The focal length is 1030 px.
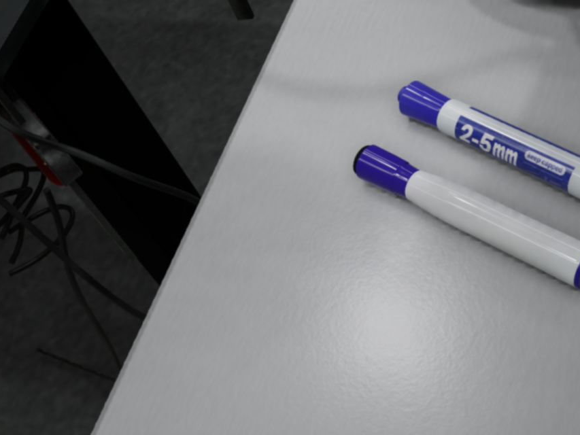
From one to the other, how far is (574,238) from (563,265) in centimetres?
1.4

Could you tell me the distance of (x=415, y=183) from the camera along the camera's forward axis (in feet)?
1.591

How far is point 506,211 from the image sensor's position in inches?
18.09

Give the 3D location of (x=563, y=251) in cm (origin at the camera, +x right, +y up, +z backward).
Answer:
(11.7, -1.5, -43.9)

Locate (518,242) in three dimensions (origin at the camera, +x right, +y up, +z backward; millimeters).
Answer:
(100, -11, -451)

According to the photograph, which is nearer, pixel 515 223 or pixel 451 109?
pixel 515 223

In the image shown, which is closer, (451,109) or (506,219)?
(506,219)

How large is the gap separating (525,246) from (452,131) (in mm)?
80

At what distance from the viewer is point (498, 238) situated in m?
0.457

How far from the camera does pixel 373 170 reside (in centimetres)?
49.8

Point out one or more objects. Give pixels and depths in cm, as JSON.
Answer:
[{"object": "white marker", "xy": [458, 202], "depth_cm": 47.0}]

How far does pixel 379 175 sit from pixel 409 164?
0.016 meters

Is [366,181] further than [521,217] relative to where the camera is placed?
Yes

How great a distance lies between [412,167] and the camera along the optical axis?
0.493 metres

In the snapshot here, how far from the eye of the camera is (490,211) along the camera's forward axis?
46.1cm

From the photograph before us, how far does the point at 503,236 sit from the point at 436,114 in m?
0.081

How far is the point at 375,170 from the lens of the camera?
0.498 meters

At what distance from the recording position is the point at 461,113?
498 mm
